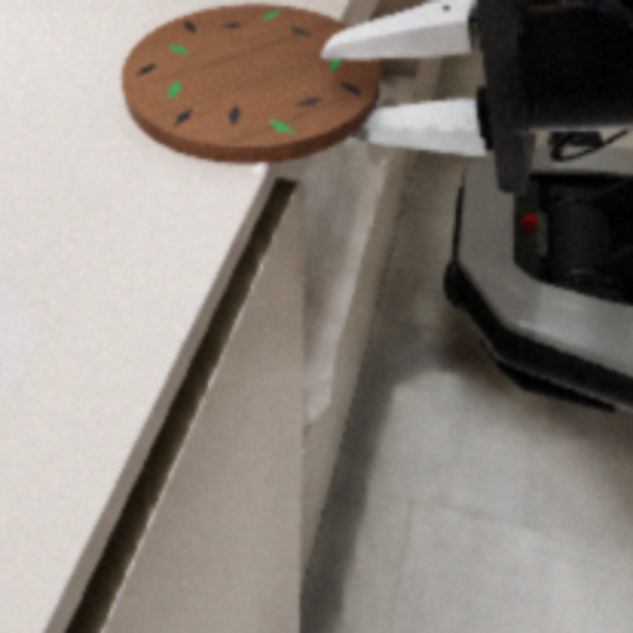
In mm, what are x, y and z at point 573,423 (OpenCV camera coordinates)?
(433, 166, 1288)

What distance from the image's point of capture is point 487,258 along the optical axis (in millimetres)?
1166

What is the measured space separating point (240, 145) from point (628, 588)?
1028 millimetres

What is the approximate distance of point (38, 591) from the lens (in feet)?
0.75

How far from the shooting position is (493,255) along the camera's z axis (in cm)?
117.0

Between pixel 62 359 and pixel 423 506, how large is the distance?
38.97 inches

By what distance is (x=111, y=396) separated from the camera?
269 mm

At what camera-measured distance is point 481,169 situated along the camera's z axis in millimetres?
1303

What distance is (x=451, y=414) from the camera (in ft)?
4.25

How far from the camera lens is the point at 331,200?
39.54 inches

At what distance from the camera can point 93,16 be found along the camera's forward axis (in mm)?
432

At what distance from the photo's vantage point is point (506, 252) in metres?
1.17

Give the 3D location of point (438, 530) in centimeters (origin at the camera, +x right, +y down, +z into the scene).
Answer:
(18.5, 30.6, 117.4)

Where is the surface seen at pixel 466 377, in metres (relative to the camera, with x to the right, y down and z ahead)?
(0.266, 0.094, 1.342)
